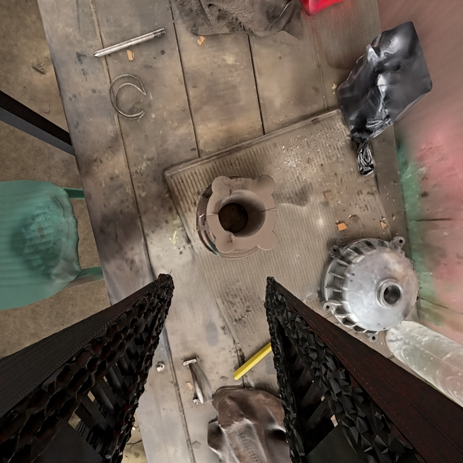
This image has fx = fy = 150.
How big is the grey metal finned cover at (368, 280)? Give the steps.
Physical span ≈ 22.1 cm
Endpoints: (366, 238), (373, 342)
Span in the image = sqrt((373 - 366)^2 + (342 - 238)^2) = 104 px
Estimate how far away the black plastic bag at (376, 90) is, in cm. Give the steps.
Physical span ≈ 12.3 cm
Endpoints: (350, 72), (406, 112)
Span in the image = sqrt((406 - 350)^2 + (112 - 72)^2) = 69 px
Depth = focal length * physical span / span in the image = 150 * 12.3 / 69 = 26.7 cm
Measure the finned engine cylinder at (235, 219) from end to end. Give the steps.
Physical span ≈ 12.1 cm
Endpoints: (234, 175), (237, 258)
Span in the image = sqrt((237 - 234)^2 + (258 - 175)^2) = 83 px
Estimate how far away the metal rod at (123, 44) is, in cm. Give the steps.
Physical span ≈ 13.0 cm
Endpoints: (94, 55), (165, 31)
Span in the image = sqrt((165 - 94)^2 + (55 - 31)^2) = 75 px
Depth = focal length * physical span / span in the image = 150 * 13.0 / 75 = 26.0 cm
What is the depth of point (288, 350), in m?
0.07
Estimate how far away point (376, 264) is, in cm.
28.6
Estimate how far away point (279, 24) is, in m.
0.29
